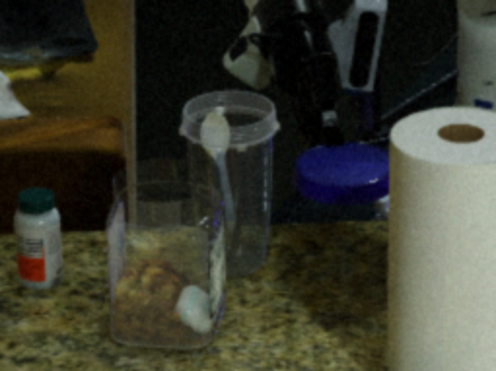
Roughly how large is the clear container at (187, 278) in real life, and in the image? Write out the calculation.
Real size ≈ 20.4 cm
Edges: (162, 157), (168, 347)
Size in pixels = √((168 − 162)² + (347 − 157)²) = 190 px
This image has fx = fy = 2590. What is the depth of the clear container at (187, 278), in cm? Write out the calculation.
Depth = focal length × real size / size in pixels = 2590 × 20.4 / 190 = 278.1 cm
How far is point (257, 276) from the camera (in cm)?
287.5
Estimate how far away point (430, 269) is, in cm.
253.2
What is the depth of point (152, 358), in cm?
271.7
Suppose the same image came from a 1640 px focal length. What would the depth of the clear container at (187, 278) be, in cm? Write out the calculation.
Depth = focal length × real size / size in pixels = 1640 × 20.4 / 190 = 176.1 cm
